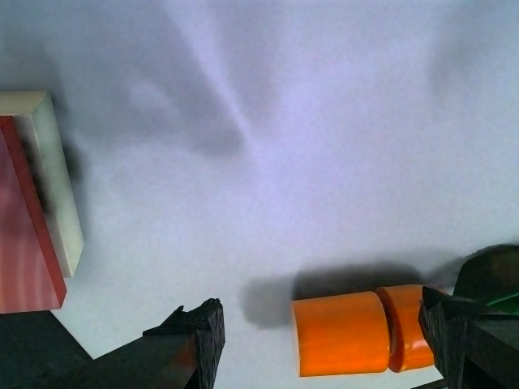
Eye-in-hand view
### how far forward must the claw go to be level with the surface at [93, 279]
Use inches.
2.8 in.

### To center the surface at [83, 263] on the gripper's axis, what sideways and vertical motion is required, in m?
The sideways and vertical offset from the gripper's axis to the surface at [83, 263] is 0.098 m to the left and 0.029 m down.

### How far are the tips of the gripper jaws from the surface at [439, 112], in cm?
10.1 cm in a straight line.

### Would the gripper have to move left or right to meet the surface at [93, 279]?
Looks like left.

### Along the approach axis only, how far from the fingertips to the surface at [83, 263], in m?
Approx. 0.068 m.

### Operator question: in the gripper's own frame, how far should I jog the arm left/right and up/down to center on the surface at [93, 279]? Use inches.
Shift 3.8 in to the left and 1.5 in down.

